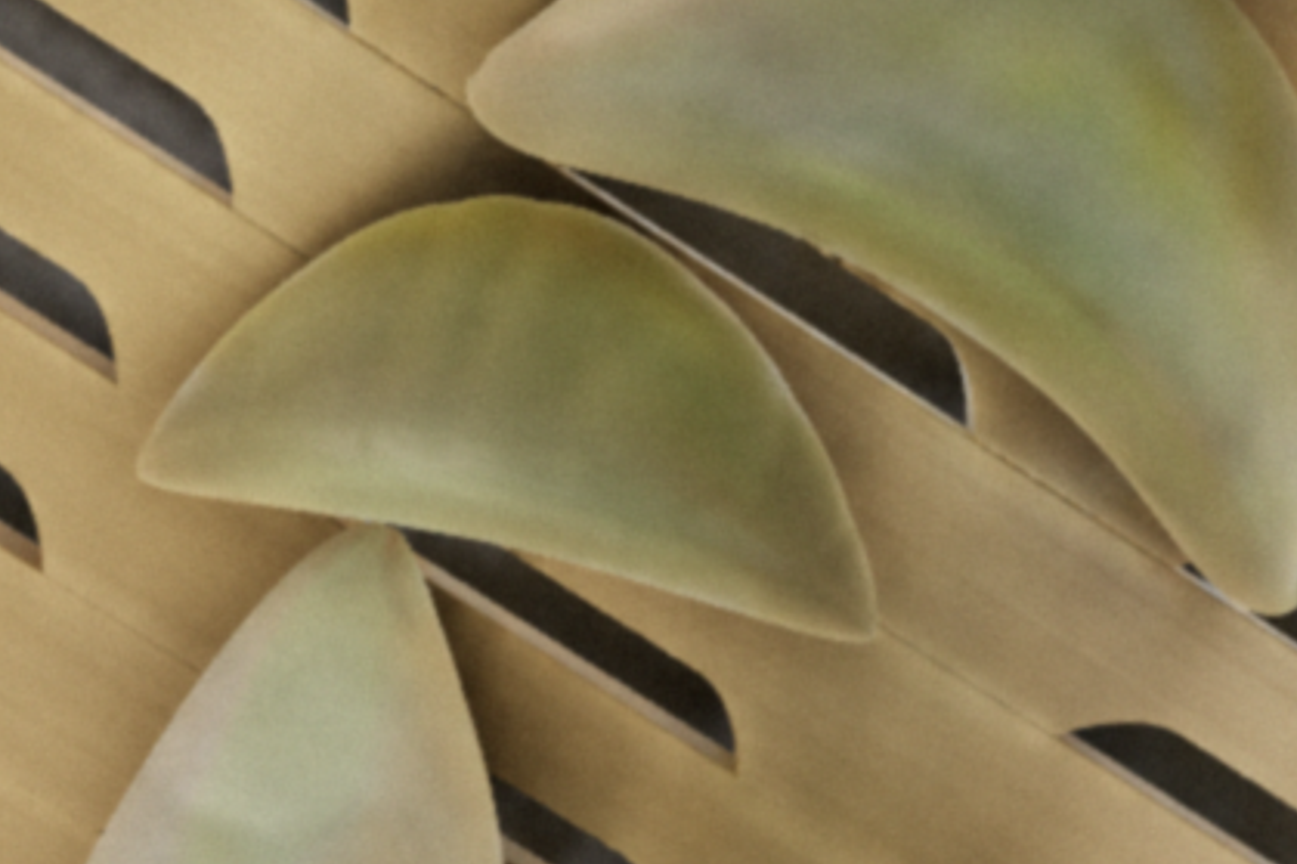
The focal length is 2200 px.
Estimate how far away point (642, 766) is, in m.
0.151
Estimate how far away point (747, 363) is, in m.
0.133
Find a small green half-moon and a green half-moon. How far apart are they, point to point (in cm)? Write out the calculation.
Small green half-moon: pixel (413, 342), depth ≈ 12.8 cm
Green half-moon: pixel (1156, 125), depth ≈ 12.0 cm
Gap across the image ≈ 4.3 cm
Depth gap = 12.8 - 12.0 = 0.8 cm
Distance = √(gap across the image² + depth gap²) = √(4.3² + 0.8²) = 4.4 cm
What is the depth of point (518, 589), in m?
0.176
